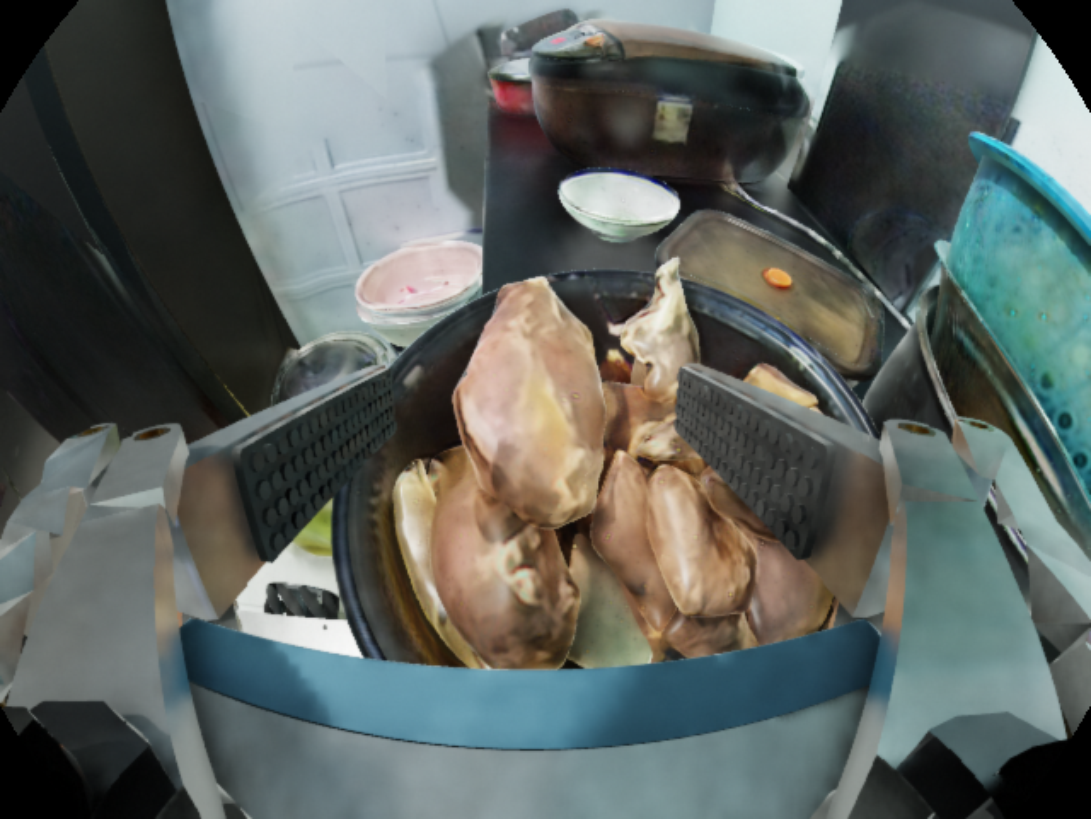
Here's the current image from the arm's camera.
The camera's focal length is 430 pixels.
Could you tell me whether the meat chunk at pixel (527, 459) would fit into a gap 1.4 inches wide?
No
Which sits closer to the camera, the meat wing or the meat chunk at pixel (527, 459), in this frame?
meat chunk
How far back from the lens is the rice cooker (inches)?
15.6
